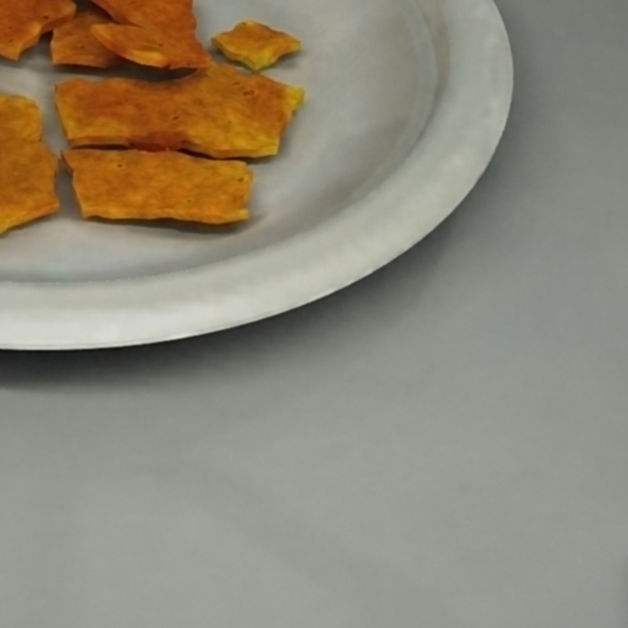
Not the pixel distance, the real one: how far is pixel (110, 520) from pixel (426, 387) in m?
0.050
Not the pixel distance, the real one: how far is pixel (45, 74) from pixel (340, 397) in m?
0.080
Not the pixel distance, the real one: how far is pixel (159, 119) from pixel (294, 120) in m?
0.023
Give me the range from the camera to pixel (159, 119). Report lengths in m.
0.279
From this vantage point, how far off is pixel (45, 74) in m?
0.290
What's the range from the camera to pixel (110, 520) in m?
0.225
So how far away from us is pixel (294, 120) in this picture in m?
0.289
